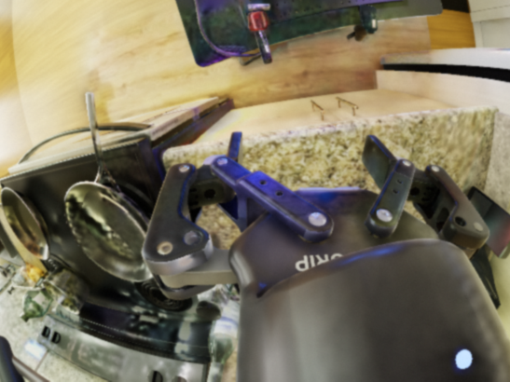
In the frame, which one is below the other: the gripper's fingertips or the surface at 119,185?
The surface at 119,185
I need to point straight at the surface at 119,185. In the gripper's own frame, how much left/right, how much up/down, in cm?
32.5 centimetres left, then 19.9 centimetres down
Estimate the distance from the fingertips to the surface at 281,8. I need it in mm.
Approx. 436 millimetres
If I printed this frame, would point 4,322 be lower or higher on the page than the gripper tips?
Lower
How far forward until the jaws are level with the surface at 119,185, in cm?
Approx. 19.4 centimetres
